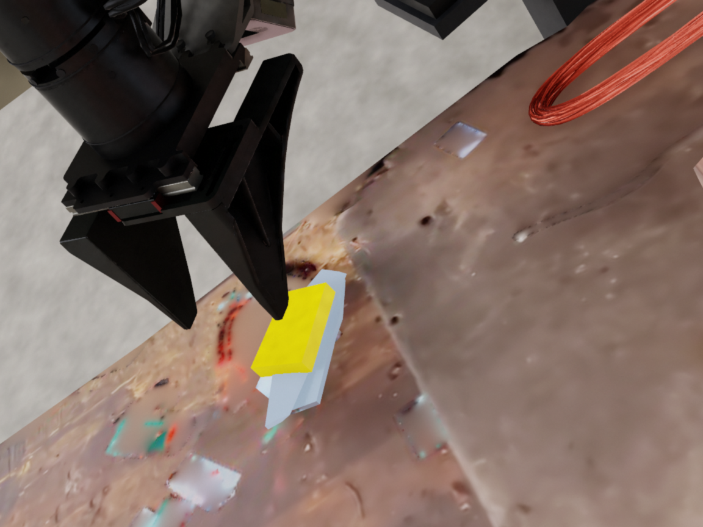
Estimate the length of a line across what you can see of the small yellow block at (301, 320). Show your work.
Actual size ≈ 5.4 cm
Opposite edges: (279, 373), (317, 284)
Apparent size = sqrt((317 - 279)^2 + (373 - 284)^2) = 97 px
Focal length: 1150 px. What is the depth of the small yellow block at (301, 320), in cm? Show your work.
Depth = focal length * actual size / apparent size = 1150 * 5.4 / 97 = 64.0 cm
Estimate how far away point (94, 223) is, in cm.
55.0
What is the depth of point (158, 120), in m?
0.512
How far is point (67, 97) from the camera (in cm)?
50.0
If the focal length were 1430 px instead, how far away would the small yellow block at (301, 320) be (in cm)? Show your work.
Depth = focal length * actual size / apparent size = 1430 * 5.4 / 97 = 79.6 cm
